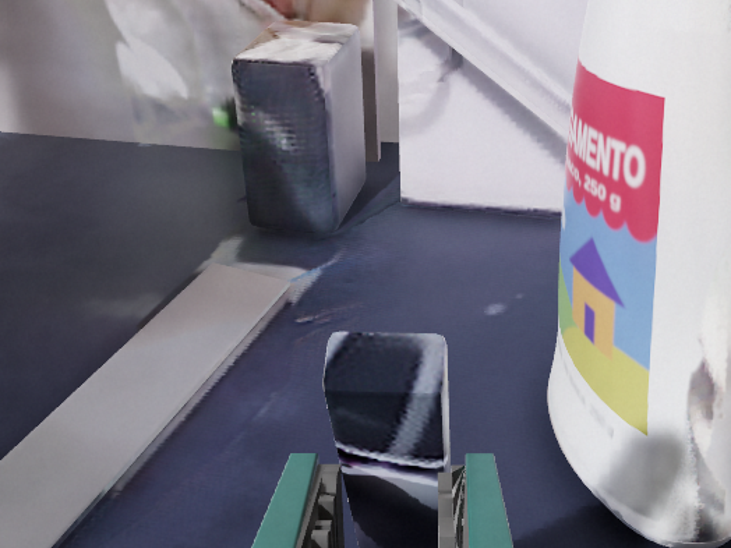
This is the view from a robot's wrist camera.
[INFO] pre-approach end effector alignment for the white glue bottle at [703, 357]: 6.1 centimetres right, 0.1 centimetres up
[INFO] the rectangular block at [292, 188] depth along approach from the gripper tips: 21.9 centimetres
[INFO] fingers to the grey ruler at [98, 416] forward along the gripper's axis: 11.3 centimetres
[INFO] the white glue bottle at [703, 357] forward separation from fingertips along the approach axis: 6.1 centimetres
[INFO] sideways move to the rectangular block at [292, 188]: 4.6 centimetres left
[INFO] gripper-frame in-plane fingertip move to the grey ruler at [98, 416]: 8.6 centimetres left, 3.9 centimetres down
